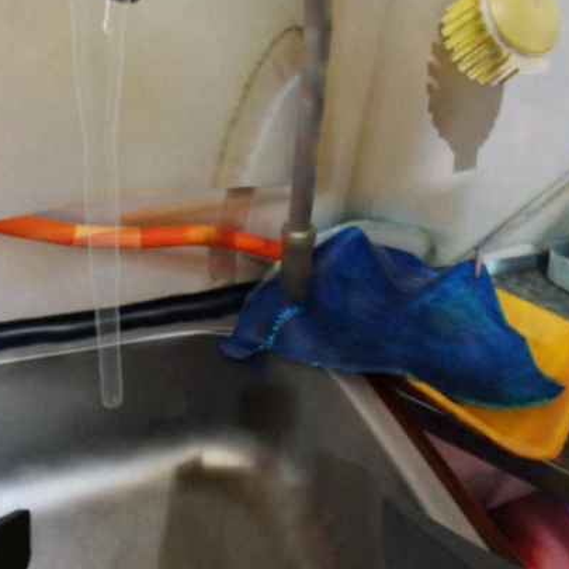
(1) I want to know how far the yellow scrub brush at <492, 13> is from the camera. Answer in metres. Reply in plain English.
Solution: The yellow scrub brush at <492, 13> appears at a camera distance of 0.234 m.
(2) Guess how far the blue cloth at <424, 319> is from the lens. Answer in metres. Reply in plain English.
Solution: In this image, the depth of the blue cloth at <424, 319> is roughly 0.330 m.
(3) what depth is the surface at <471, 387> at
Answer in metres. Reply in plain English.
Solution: The scene depth at the surface at <471, 387> is 0.299 m.
